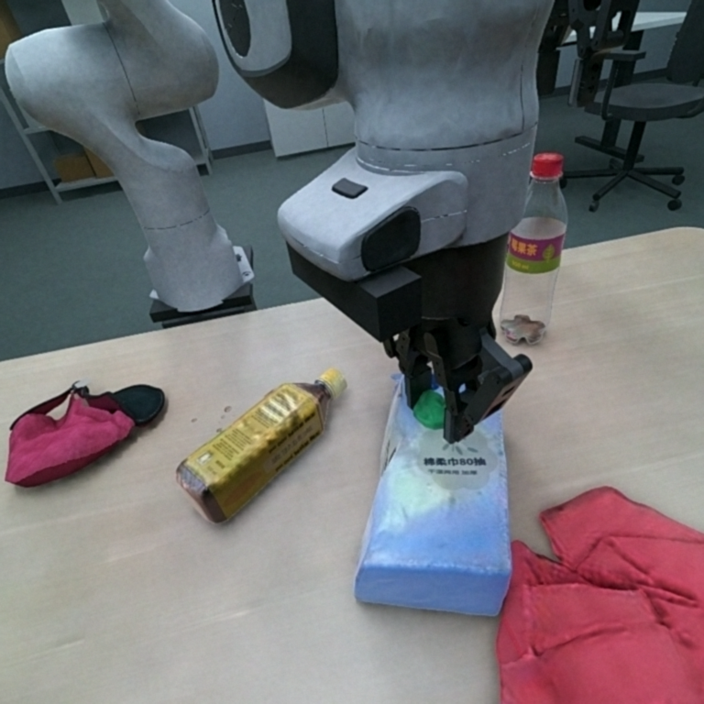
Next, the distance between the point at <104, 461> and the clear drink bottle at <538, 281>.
Roughly 55.8 cm in a straight line.

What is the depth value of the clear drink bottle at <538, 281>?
Estimated at 52.1 cm.

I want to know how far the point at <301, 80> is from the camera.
Somewhere near 20.7 cm.

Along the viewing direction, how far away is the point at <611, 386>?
I'd estimate 51.6 cm.

